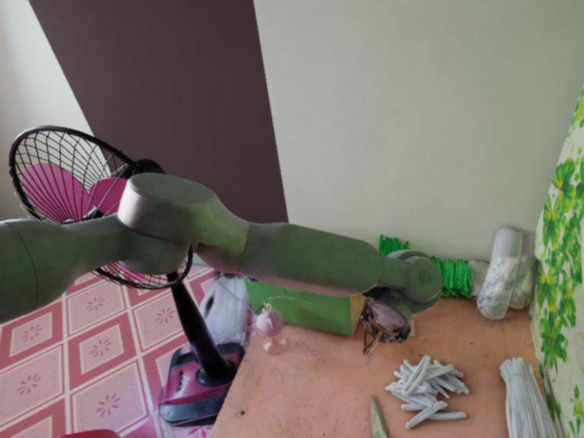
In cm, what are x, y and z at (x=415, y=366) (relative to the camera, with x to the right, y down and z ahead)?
(25.0, 29.7, 76.0)

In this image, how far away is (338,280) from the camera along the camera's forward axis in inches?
18.70

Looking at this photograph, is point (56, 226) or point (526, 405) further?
point (526, 405)

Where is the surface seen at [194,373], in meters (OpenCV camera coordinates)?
(-0.321, 0.509, 1.238)

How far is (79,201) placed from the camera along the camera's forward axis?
0.72 meters

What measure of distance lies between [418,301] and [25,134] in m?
0.68

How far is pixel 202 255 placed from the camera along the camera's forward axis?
0.47m

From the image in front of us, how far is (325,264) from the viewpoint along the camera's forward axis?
47.5 cm

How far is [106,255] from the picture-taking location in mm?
419

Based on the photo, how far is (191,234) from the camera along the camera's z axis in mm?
437

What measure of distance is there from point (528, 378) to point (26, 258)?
0.80 meters

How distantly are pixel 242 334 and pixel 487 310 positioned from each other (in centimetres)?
84.2

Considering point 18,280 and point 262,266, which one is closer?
point 18,280

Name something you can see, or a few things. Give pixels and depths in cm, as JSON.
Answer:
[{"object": "white fuzzy stem", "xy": [409, 423], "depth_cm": 68.5}, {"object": "black handled scissors", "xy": [376, 430], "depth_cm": 68.5}]

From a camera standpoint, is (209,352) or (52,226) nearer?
(52,226)

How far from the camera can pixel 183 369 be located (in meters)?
1.25

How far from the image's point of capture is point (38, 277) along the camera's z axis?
1.056ft

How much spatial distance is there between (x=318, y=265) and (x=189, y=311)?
0.64 metres
